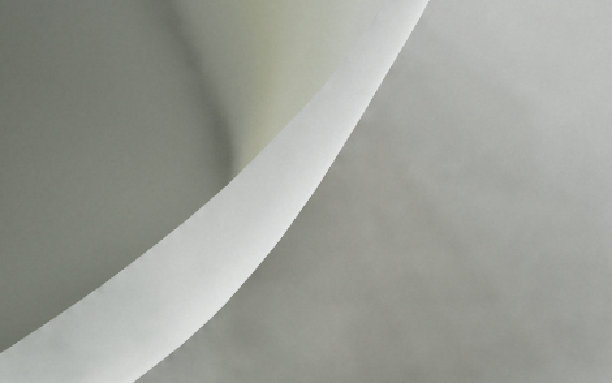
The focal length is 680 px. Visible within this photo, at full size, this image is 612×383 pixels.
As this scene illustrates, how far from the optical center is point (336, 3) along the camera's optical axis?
0.074 meters

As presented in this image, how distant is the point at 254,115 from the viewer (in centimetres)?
10.6

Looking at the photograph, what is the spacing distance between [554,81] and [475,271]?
43 millimetres

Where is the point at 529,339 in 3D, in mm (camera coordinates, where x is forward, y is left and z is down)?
(115, -37, 25)

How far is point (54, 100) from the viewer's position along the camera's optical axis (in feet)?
0.388

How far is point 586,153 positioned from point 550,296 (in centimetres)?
2.9

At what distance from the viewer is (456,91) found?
0.133 m

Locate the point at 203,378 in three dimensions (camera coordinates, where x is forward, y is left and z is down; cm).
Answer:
(10.4, 1.6, 3.0)

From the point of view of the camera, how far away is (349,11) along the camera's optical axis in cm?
6.8

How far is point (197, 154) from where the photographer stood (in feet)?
0.388

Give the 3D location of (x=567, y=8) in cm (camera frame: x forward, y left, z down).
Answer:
(14.4, -5.1, -3.5)

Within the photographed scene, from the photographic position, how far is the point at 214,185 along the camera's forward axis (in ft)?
0.379

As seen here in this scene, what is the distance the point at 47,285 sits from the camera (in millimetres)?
105

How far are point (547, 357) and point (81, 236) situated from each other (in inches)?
3.15

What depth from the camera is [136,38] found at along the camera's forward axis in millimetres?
126

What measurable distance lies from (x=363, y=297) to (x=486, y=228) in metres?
0.026

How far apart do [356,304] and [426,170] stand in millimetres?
29
